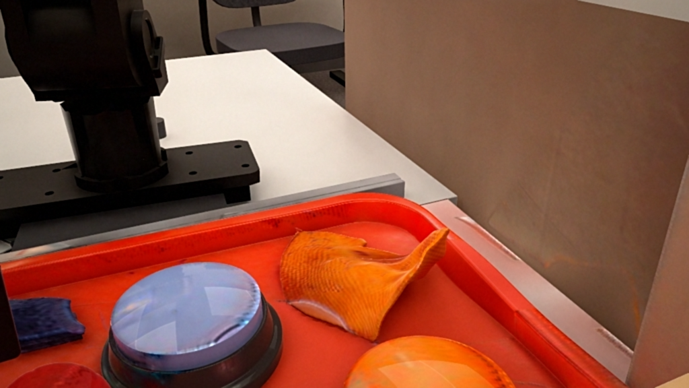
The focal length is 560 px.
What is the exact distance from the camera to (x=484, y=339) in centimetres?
29.0

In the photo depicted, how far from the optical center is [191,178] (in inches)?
16.40

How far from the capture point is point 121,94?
14.98 inches

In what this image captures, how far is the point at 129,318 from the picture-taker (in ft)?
0.843

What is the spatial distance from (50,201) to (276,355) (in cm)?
22.0

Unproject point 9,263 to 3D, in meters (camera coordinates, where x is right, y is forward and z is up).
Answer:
(-0.200, 0.333, -0.042)

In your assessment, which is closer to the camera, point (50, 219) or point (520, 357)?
point (520, 357)

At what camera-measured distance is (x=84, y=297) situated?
0.326 m

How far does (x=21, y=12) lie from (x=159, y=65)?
0.082 meters

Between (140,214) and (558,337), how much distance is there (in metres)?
0.286

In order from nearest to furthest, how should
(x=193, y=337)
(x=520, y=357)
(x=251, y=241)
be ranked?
(x=193, y=337)
(x=520, y=357)
(x=251, y=241)

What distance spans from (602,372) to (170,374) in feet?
0.630

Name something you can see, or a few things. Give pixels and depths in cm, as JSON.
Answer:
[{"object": "orange cloth", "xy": [363, 293], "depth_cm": 29.6}]

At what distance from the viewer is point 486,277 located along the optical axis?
315 mm

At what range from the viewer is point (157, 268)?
0.351 metres

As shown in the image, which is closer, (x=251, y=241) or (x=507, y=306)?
(x=507, y=306)

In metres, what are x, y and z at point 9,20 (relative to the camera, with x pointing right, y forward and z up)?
(-0.194, 0.324, 0.101)

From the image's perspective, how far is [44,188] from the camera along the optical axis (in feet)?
1.325
